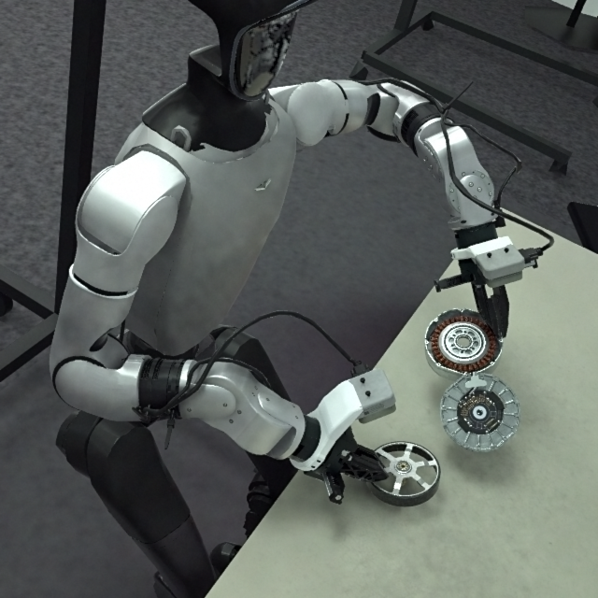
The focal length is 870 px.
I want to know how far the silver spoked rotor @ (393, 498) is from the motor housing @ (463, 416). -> 141 millimetres
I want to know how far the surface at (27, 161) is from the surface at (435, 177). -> 1886 millimetres
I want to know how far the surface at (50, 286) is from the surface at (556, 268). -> 1361 millimetres
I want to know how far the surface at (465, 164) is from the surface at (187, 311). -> 369 millimetres
